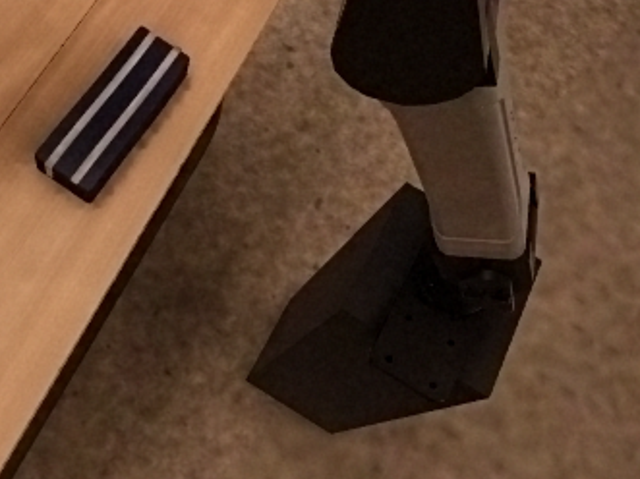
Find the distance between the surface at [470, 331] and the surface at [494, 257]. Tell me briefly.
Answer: approx 150 mm
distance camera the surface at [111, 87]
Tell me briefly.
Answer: 585 mm.
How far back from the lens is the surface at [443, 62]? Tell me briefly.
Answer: The depth is 293 mm.
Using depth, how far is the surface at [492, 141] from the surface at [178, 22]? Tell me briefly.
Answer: ~391 mm
